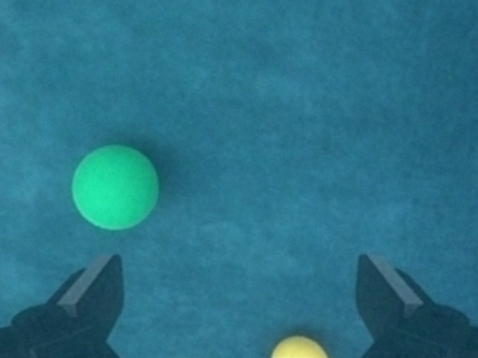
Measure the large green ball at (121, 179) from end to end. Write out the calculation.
Actual size ≈ 5.9 cm
Opposite edges: (85, 216), (144, 157)
Size in pixels = √((144 − 85)² + (216 − 157)²) = 83 px
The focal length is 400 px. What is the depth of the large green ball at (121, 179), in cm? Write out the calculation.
Distance = focal length × actual size ÷ size in pixels = 400 × 5.9 ÷ 83 = 28.4 cm
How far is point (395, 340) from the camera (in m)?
0.08
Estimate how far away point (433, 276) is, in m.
0.35
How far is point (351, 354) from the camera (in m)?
0.37
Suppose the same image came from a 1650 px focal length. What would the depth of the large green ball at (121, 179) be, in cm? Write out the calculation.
Distance = focal length × actual size ÷ size in pixels = 1650 × 5.9 ÷ 83 = 117.3 cm
